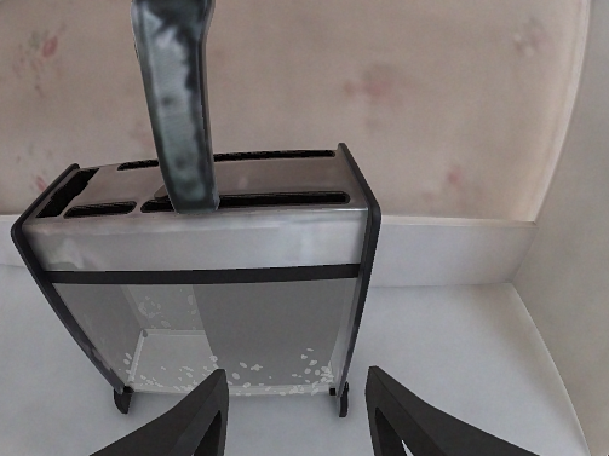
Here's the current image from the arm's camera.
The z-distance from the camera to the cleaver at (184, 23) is 9.3 cm.
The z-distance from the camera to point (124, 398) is 23.6 cm.
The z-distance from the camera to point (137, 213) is 14.2 cm.
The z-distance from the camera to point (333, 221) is 15.1 cm.
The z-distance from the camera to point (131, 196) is 15.5 cm.
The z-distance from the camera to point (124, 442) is 4.8 cm.
